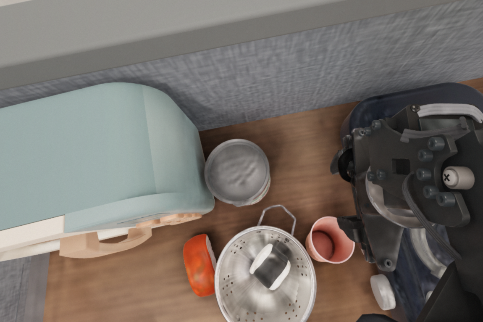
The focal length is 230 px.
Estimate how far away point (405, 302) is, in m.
0.20
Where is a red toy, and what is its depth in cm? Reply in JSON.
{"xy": [198, 265], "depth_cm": 23.6}
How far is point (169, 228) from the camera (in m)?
0.28
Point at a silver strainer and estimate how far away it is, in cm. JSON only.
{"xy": [274, 314], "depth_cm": 22.8}
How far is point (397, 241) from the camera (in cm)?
15.5
